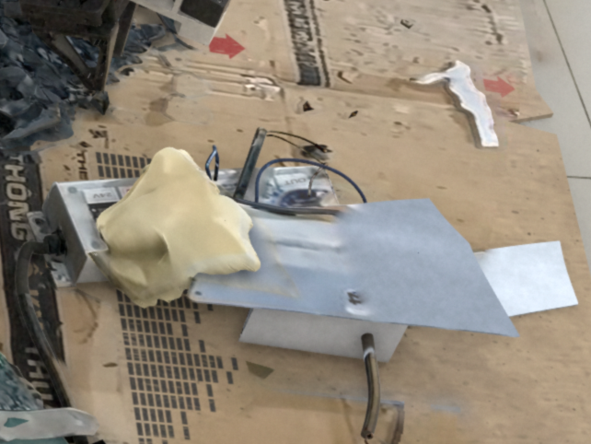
(1) Tell me the distance from the viewpoint to the blue-grey flat sheet @ column 330, row 268. (in meters)
Solution: Depth: 2.19 m.
(2) Quick one: depth of the yellow glove @ column 171, row 194? (in meters)
Solution: Approximately 2.17 m.
(3) Any idea how far the blue-grey flat sheet @ column 330, row 268 is from the spot at column 486, row 265? (in meters)
Solution: Around 0.18 m.
(4) Compute the depth of the spot at column 163, row 70 in camera coordinates. (in meters)
Solution: It's 2.36 m away.
(5) What's the distance to the spot at column 341, row 295 from the camera position? (in meters)
Solution: I'd say 2.19 m.
(6) What depth would a depth sensor at the camera report for the spot at column 579, row 227? (in meters)
Solution: Depth: 2.41 m.
(7) Depth to the spot at column 545, row 374, please. (in meters)
Solution: That's 2.28 m.
(8) Estimate the distance from the camera to the spot at column 108, row 196. (in meters)
Solution: Roughly 2.20 m from the viewpoint.
